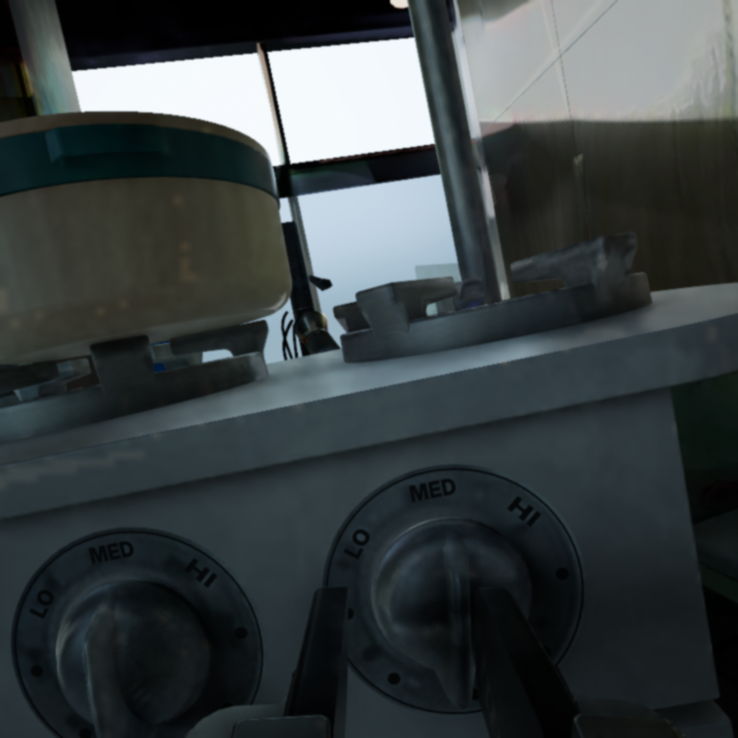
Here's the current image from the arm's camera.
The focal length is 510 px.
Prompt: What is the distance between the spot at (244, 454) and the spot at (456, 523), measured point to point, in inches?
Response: ~2 inches

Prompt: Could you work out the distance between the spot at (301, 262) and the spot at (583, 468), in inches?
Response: It comes to 73 inches.

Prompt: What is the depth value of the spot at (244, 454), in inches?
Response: Looks like 4 inches.

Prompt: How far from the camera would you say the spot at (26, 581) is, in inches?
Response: Roughly 5 inches.

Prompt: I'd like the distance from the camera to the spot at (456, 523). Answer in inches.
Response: 4 inches, roughly.

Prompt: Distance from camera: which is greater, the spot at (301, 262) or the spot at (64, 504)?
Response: The more distant is the spot at (301, 262).

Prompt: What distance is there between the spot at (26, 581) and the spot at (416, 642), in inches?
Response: I'd say 4 inches.

